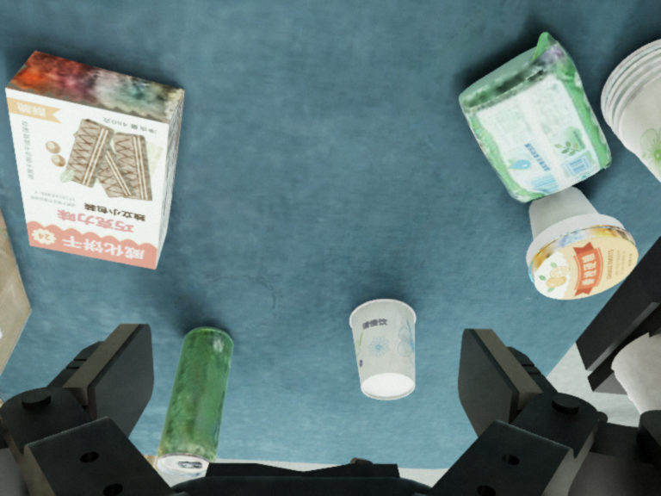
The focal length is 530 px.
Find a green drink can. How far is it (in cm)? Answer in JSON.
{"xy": [193, 410], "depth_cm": 51.9}
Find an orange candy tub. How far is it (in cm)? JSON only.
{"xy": [582, 222], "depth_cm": 39.4}
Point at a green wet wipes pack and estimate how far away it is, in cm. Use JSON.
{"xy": [535, 121], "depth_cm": 35.9}
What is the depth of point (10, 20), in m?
0.345
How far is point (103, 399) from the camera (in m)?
0.112
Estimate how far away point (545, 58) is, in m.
0.338
